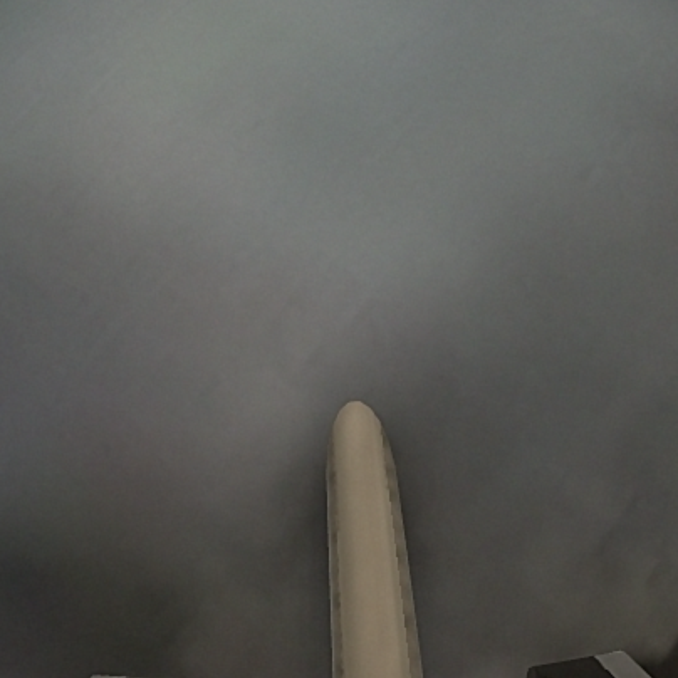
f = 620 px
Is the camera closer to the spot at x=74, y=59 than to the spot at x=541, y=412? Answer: No.
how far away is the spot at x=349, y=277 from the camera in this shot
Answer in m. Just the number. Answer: 0.117
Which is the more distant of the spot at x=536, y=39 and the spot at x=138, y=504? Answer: spot at x=536, y=39
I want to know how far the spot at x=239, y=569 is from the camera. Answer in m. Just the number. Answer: 0.104
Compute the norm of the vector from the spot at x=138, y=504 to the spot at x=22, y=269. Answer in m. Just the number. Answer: 0.059
